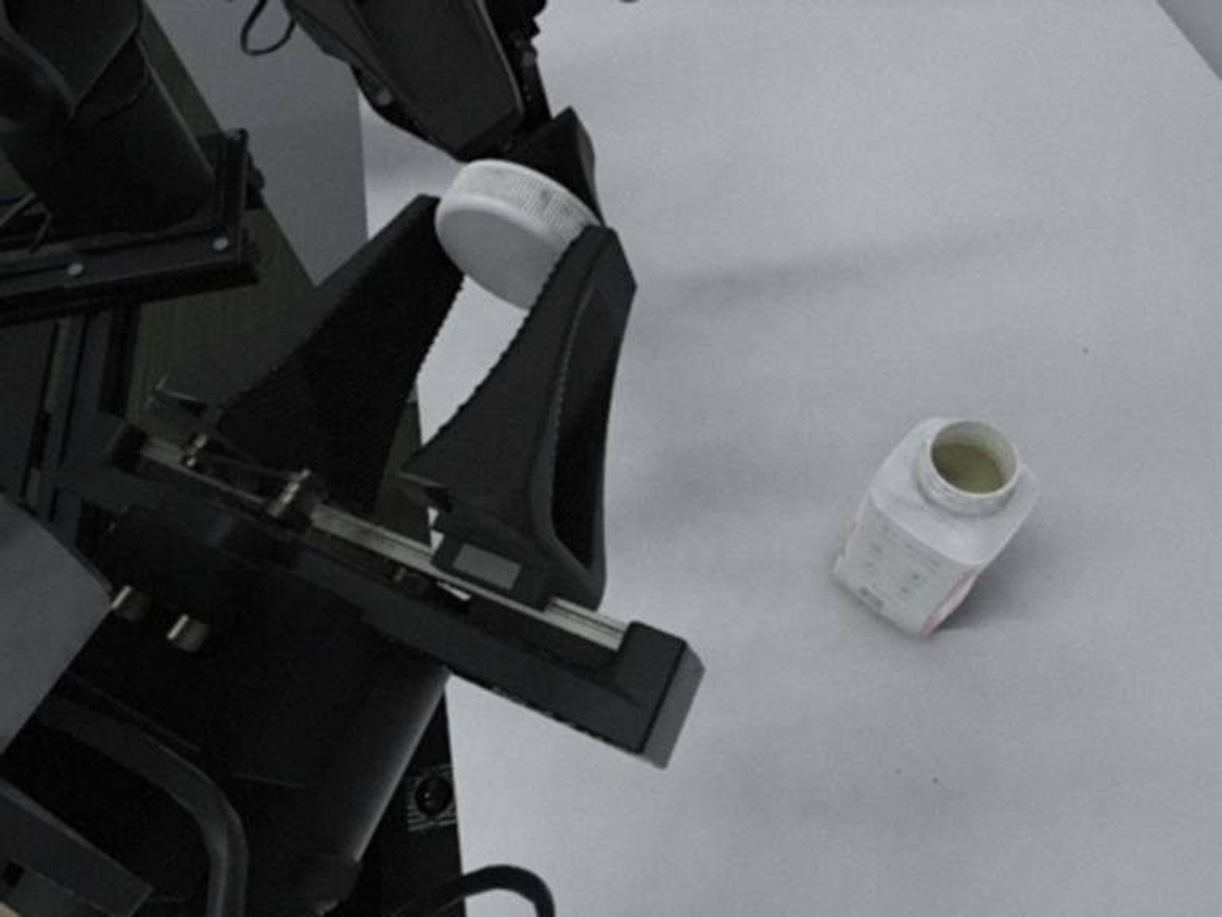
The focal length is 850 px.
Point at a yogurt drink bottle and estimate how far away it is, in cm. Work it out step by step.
Location: (968, 507)
Edges: (876, 472), (991, 560)
Apparent size = √((991 - 876)² + (560 - 472)²) = 145 px
Actual size ≈ 5.7 cm
Depth = focal length × actual size / apparent size = 850 × 5.7 / 145 = 33.4 cm
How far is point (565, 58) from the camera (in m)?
0.65
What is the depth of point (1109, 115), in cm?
58.1
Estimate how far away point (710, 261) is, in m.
0.55
